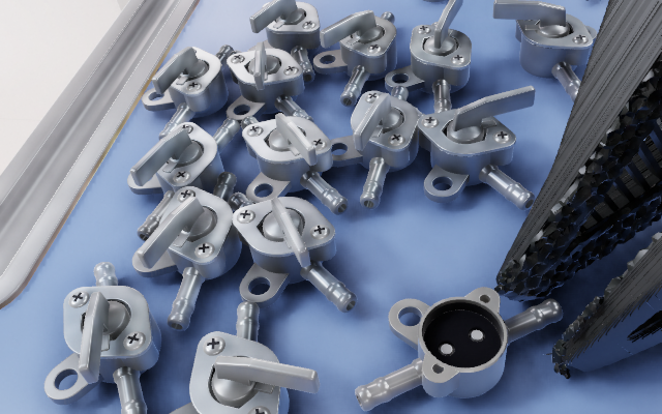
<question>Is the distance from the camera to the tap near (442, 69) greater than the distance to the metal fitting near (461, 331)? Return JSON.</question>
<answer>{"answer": true}</answer>
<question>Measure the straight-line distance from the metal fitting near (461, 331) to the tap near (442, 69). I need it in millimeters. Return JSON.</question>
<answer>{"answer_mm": 105}</answer>
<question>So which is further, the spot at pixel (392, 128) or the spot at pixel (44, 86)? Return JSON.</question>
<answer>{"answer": "spot at pixel (44, 86)"}</answer>
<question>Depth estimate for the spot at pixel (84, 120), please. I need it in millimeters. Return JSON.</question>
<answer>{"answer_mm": 264}</answer>
